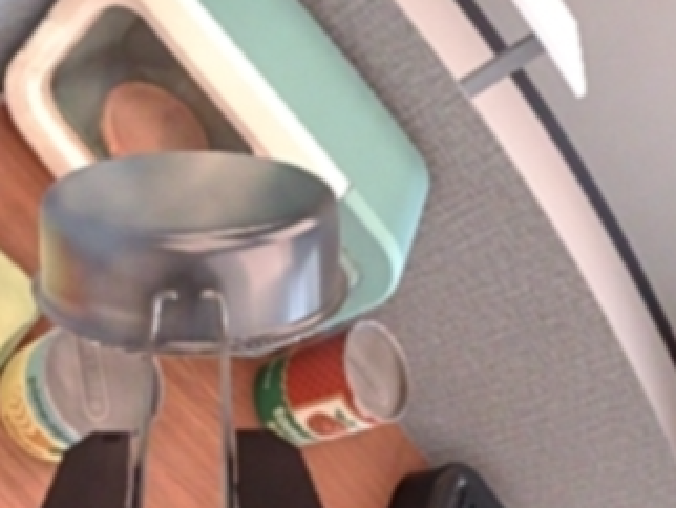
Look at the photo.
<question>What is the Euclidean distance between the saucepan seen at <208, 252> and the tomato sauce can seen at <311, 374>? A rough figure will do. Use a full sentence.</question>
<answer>A string stretched from the saucepan seen at <208, 252> to the tomato sauce can seen at <311, 374> would measure 0.26m.</answer>
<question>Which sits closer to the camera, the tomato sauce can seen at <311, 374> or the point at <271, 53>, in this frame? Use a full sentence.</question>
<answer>Of the two, the tomato sauce can seen at <311, 374> and the point at <271, 53>, the one nearest the camera is the point at <271, 53>.</answer>
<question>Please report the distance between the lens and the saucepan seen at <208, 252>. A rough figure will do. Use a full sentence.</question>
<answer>Looking through the camera, the saucepan seen at <208, 252> is about 0.15m away.</answer>
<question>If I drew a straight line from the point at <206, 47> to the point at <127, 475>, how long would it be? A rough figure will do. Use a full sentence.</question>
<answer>The estimated distance from the point at <127, 475> to the point at <206, 47> is 0.23m.</answer>
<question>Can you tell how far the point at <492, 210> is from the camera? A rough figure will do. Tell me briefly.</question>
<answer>The point at <492, 210> sits 0.41m from the camera.</answer>
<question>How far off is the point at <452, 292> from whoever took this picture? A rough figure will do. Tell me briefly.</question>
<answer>The point at <452, 292> is at a depth of 0.46m.</answer>
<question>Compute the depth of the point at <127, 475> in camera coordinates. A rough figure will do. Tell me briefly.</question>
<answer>The scene depth at the point at <127, 475> is 0.10m.</answer>
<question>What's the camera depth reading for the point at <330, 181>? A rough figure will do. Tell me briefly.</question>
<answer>The point at <330, 181> sits 0.31m from the camera.</answer>
